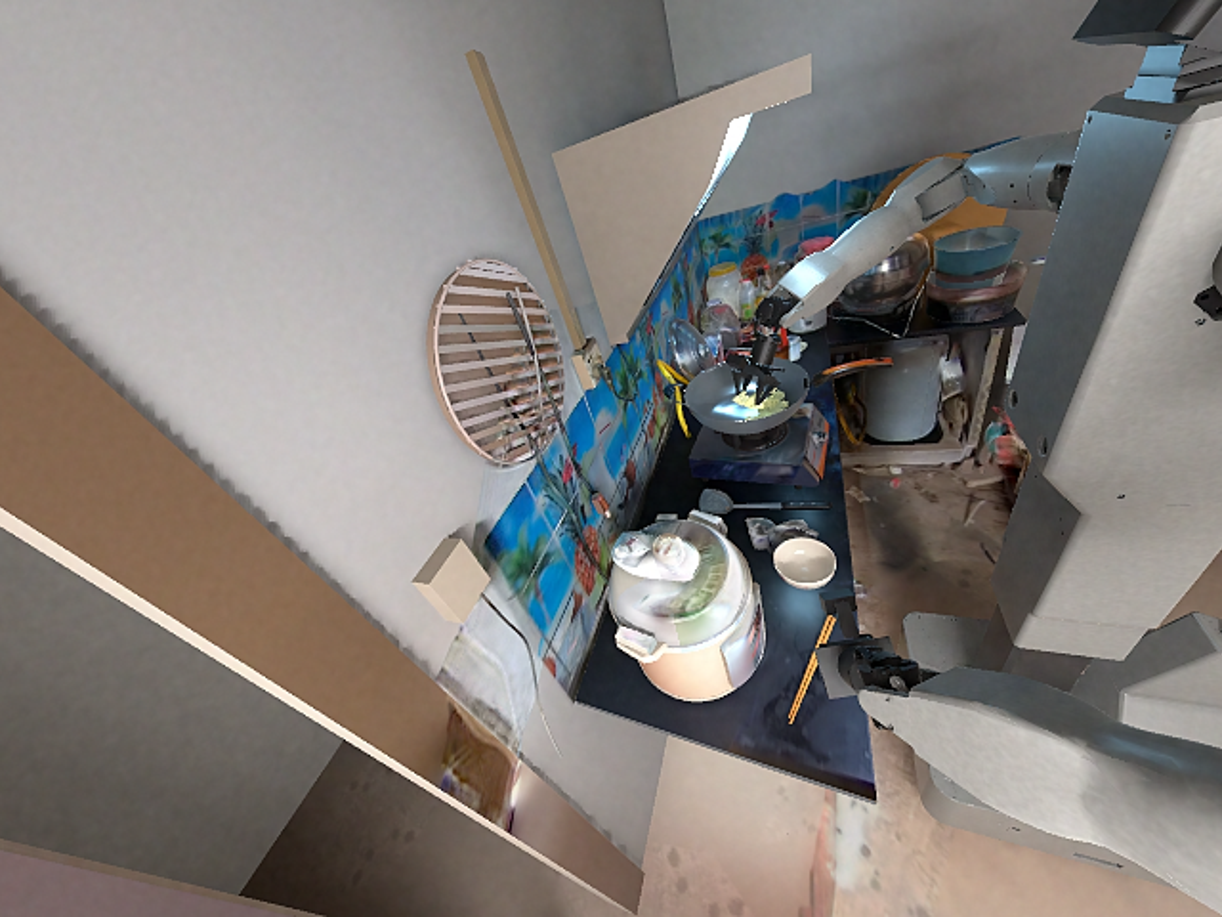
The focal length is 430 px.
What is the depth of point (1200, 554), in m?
0.60
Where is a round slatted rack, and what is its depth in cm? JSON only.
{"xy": [449, 373], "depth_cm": 61.0}
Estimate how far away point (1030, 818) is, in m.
0.35
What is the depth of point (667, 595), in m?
0.75
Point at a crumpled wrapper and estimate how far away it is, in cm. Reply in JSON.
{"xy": [770, 541], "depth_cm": 106.2}
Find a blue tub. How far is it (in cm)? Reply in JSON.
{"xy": [974, 258], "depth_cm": 149.9}
